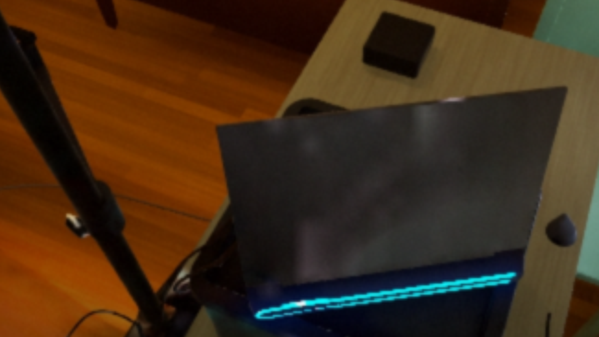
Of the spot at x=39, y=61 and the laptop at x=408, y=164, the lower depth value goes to the laptop at x=408, y=164.
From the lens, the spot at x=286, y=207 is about 66.3 centimetres away.
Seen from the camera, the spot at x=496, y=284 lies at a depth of 77.3 centimetres.
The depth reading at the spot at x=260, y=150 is 61.1 centimetres.
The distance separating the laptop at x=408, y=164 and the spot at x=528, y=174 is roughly 14.4 centimetres.
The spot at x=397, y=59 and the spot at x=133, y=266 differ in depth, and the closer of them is the spot at x=133, y=266.
